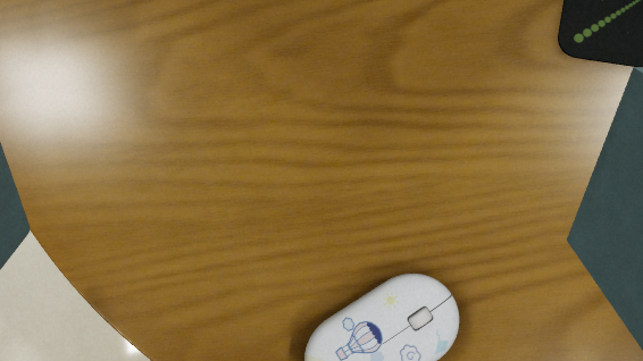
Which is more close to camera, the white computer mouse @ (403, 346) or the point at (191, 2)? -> Going with the white computer mouse @ (403, 346).
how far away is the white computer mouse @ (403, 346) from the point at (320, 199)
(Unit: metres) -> That's roughly 0.112 metres.
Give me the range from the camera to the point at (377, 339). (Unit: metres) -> It's roughly 0.314 metres from the lens.
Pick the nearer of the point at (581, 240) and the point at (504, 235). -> Should be the point at (581, 240).
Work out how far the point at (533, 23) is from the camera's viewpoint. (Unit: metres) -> Approximately 0.348 metres.
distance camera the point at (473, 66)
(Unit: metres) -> It's 0.348 metres away.
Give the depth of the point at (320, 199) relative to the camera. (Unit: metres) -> Somewhere near 0.348 metres.
